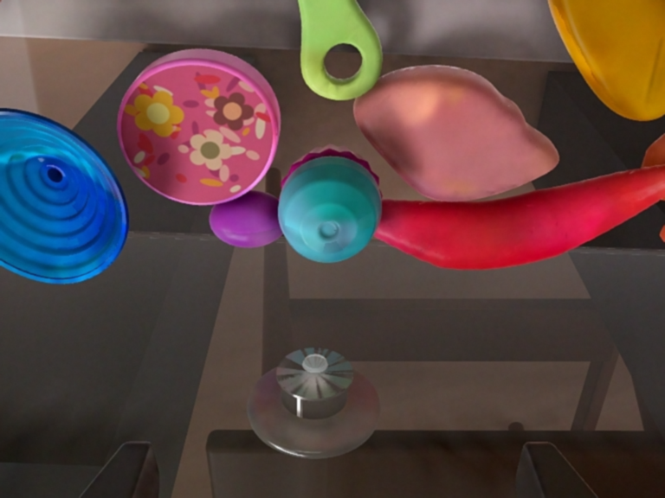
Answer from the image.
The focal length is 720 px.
Prompt: Measure the pinkish-brown toy food at pixel 429,128 to the pink round flower-patterned toy at pixel 212,150, straight line.
(a) 3.6 cm (b) 6.6 cm
Response: b

Prompt: Estimate the distance between the camera and the pinkish-brown toy food at pixel 429,128.
(a) 37.3 cm (b) 21.3 cm
Response: b

Prompt: what is distance between the spot at 162,134 and the red toy chilli at pixel 486,226
(a) 10.3 cm (b) 17.9 cm
Response: a

Prompt: Judge whether the red toy chilli at pixel 486,226 lies more than 9 cm away from the camera.
(a) No (b) Yes
Response: b

Prompt: how about the pink round flower-patterned toy at pixel 212,150, is it farther than 50 cm from the camera
(a) Yes (b) No
Response: b

Prompt: I want to know how far the spot at 316,63 is from the spot at 135,93.
(a) 2.8 cm (b) 5.3 cm (c) 10.1 cm (d) 19.2 cm
Response: b

Prompt: Judge whether the spot at 306,4 lies more than 10 cm away from the camera.
(a) No (b) Yes
Response: b

Prompt: Tell me the distance from the camera to the spot at 371,185.
(a) 21.1 cm (b) 10.9 cm
Response: a

